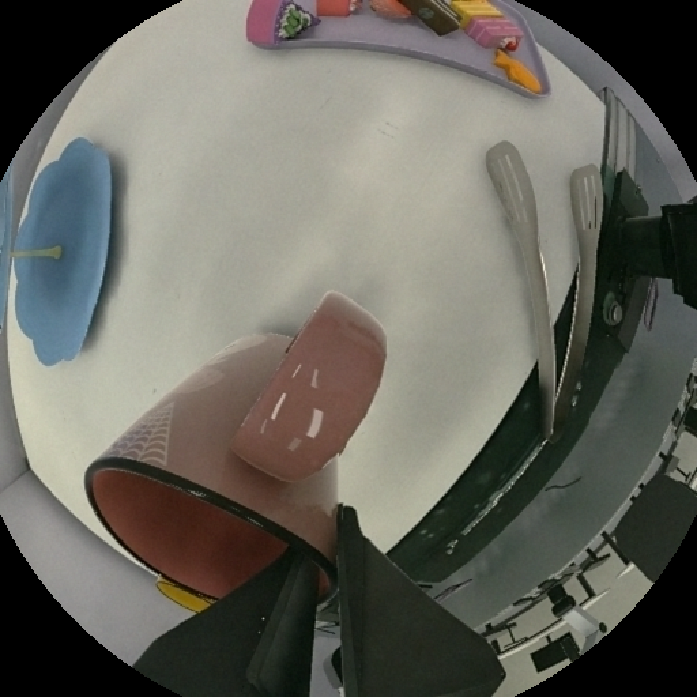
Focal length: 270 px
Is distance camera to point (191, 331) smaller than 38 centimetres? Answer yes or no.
Yes.
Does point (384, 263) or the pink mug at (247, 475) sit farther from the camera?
Point (384, 263).
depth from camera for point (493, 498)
23.6 centimetres.
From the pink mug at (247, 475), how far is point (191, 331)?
17.9 centimetres.
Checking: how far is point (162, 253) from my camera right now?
17.4 centimetres.
